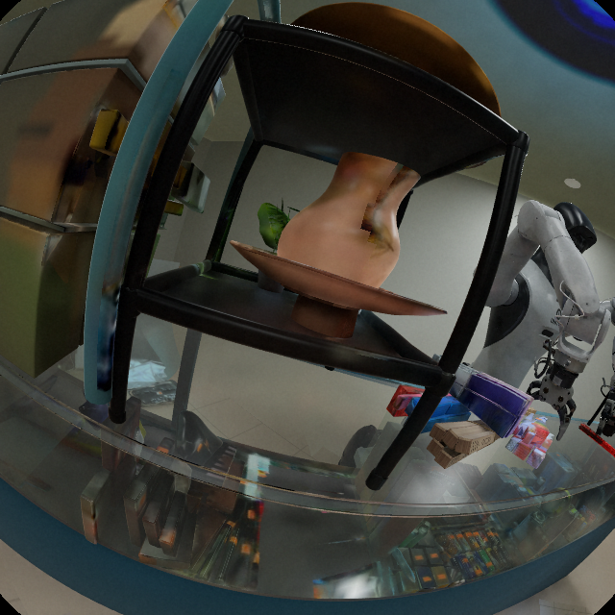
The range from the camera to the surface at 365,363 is two hundred twenty-four millimetres.
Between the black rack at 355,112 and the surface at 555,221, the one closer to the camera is the black rack at 355,112.
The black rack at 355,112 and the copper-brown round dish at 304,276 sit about two hundred seventeen millimetres from each other.
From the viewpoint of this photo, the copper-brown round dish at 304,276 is two hundred nineteen millimetres away.
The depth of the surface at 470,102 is one hundred eighty-two millimetres.
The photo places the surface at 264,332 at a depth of two hundred thirteen millimetres.
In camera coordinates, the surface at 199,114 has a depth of one hundred seventy-eight millimetres.
